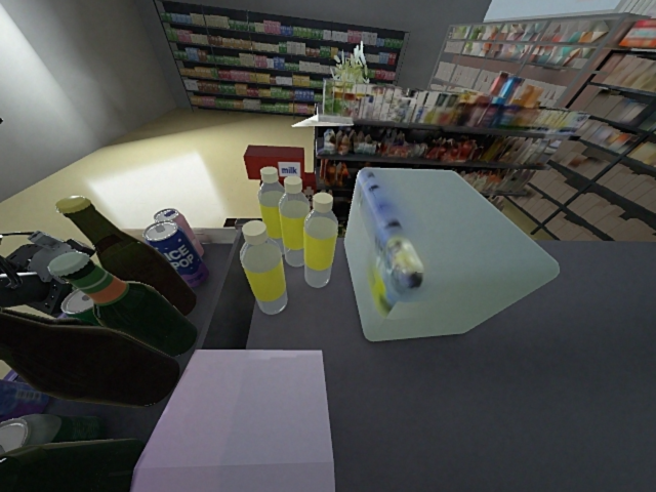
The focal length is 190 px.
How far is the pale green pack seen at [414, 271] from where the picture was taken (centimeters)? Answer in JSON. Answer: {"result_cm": 24.9}
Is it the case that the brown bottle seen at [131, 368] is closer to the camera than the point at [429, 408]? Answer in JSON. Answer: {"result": true}
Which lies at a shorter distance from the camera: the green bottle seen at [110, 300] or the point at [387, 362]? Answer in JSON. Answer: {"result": "green bottle seen at [110, 300]"}
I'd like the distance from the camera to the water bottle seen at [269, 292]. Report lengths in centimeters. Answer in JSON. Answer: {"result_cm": 37.1}
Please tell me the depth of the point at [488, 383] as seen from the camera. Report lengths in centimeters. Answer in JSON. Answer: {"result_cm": 39.4}
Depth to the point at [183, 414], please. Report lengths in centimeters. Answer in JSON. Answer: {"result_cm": 14.1}
